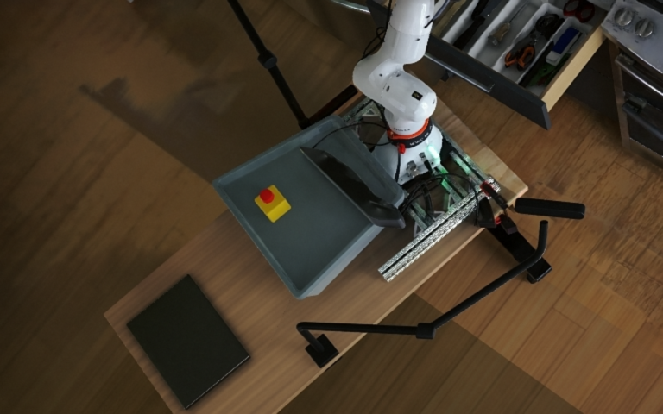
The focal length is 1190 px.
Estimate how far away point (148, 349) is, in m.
3.494
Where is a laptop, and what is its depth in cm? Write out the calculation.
Pixel: (190, 335)
Edges: (154, 366), (220, 317)
Size in pixels = sqrt((220 - 154)**2 + (366 - 317)**2) = 82 px
Physical size ~ 24.0 cm
Depth = focal length * physical size / size in pixels = 1190 * 24.0 / 82 = 348.3 cm
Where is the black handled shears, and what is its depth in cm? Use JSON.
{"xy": [553, 27], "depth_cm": 356.7}
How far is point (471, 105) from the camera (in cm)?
441.0
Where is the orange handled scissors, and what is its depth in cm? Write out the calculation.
Pixel: (521, 53)
Edges: (505, 63), (535, 52)
Size in pixels = sqrt((535 - 505)**2 + (63 - 52)**2) = 32 px
Physical size ~ 9.2 cm
Depth = focal length * physical size / size in pixels = 1190 * 9.2 / 32 = 342.1 cm
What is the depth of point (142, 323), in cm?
353.4
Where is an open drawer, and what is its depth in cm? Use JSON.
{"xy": [455, 62], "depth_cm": 357.6}
